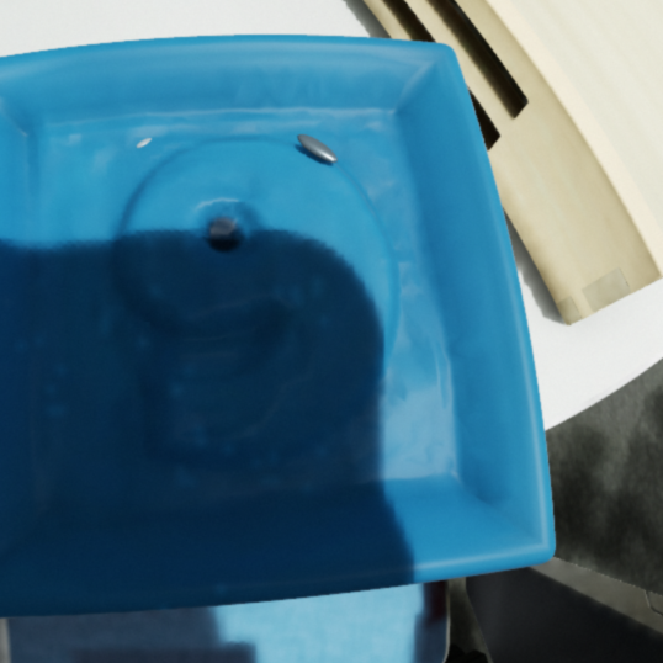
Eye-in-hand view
Between pixel (544, 334) and the blue block seen at (270, 210), the one closer to the camera is the blue block seen at (270, 210).
Comparing how far pixel (162, 456) and the wooden tray seen at (588, 3) are from the camera, the farther is the wooden tray seen at (588, 3).
Along the camera's viewing axis, pixel (221, 164) is 6.4 cm out.
Measured from the camera, pixel (595, 24) is 19.8 cm away.
Pixel (401, 627) is at a depth of 10.8 cm.
Between pixel (96, 5) and pixel (370, 43), the greater distance from the camera belongs to pixel (96, 5).
